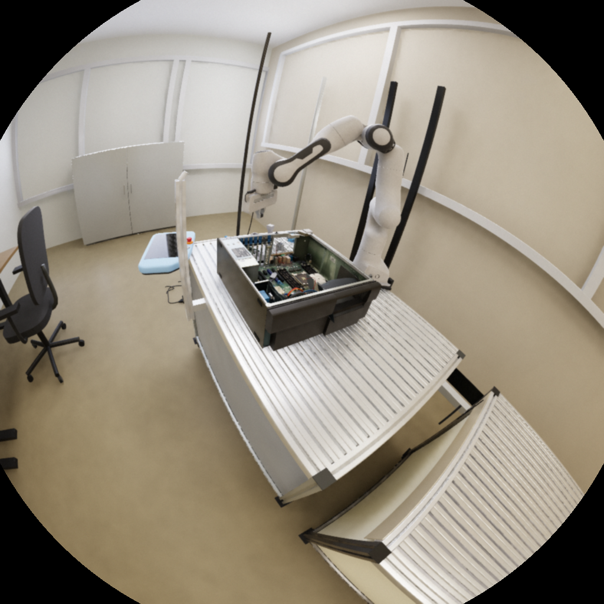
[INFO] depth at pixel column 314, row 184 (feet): 8.0
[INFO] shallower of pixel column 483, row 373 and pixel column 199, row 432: pixel column 199, row 432
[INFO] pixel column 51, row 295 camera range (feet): 3.2
